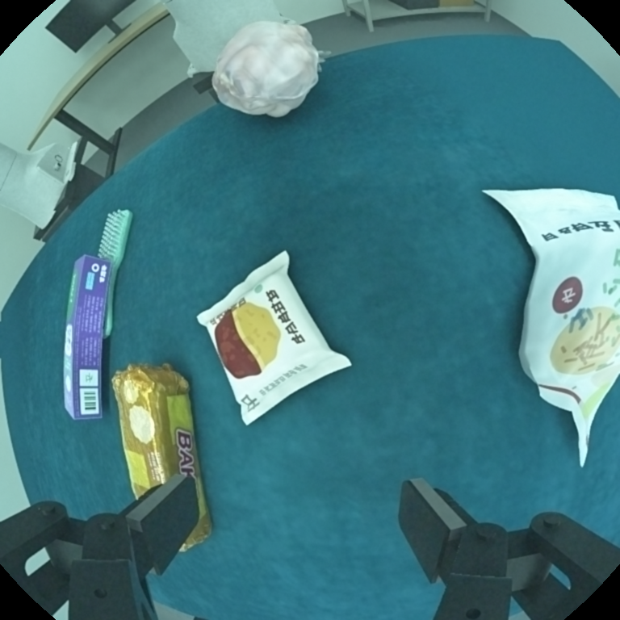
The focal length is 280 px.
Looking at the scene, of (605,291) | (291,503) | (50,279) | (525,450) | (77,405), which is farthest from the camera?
(50,279)

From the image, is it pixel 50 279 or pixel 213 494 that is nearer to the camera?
pixel 213 494

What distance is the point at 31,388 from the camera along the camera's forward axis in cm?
34.1

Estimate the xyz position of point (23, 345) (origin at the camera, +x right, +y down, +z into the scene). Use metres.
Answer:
(-0.640, 0.078, 0.373)

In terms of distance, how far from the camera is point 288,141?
235 mm

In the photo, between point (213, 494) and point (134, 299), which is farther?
point (134, 299)

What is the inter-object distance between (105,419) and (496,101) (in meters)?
0.572

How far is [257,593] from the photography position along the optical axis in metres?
0.176

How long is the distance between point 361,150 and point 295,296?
0.143 metres

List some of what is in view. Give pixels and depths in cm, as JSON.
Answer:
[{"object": "small white snack packet", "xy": [261, 311], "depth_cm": 18.9}, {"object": "pinkish-white lumpy ball", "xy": [280, 68], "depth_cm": 16.8}, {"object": "white snack bag", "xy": [581, 257], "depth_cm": 11.6}]

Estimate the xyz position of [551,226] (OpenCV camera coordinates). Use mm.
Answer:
(172, -59, 137)

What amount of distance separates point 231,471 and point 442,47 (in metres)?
0.528

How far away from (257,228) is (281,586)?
1.136ft

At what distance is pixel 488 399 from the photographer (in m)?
0.160

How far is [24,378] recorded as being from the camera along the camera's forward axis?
0.358 metres

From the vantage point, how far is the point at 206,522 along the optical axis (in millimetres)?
191

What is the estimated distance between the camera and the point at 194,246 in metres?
0.245

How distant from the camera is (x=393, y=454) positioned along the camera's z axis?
6.79 inches
